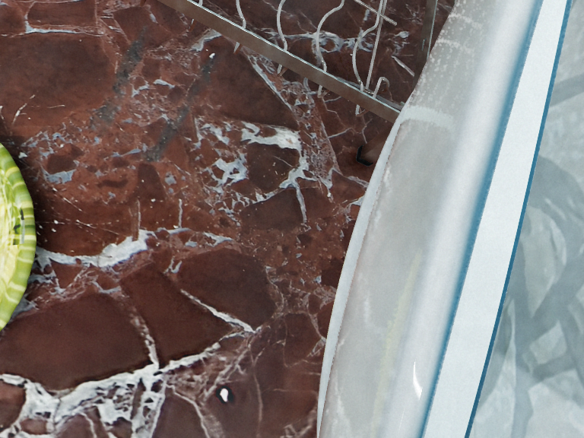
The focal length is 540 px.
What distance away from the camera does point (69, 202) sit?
1.117ft

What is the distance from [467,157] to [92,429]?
0.319 m

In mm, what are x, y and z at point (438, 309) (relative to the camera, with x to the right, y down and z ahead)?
(14, 8, 50)

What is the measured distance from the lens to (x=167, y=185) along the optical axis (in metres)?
0.373

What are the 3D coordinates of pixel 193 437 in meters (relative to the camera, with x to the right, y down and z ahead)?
(-0.062, 0.137, 0.336)

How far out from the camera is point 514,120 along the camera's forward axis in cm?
19.4

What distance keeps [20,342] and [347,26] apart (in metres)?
0.369

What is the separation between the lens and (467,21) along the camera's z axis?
66 millimetres

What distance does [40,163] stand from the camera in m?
0.339

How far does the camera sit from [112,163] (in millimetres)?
359

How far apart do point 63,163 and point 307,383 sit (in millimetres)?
222

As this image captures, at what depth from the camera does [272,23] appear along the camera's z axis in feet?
1.485

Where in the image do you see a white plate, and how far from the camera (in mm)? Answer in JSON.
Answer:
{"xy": [426, 287], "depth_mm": 51}

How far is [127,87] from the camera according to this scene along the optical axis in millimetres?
379

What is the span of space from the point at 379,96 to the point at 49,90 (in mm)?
273

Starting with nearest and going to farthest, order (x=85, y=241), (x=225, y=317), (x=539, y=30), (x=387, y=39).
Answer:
(x=539, y=30), (x=85, y=241), (x=225, y=317), (x=387, y=39)

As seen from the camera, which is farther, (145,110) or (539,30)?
(145,110)

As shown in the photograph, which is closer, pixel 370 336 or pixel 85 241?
pixel 370 336
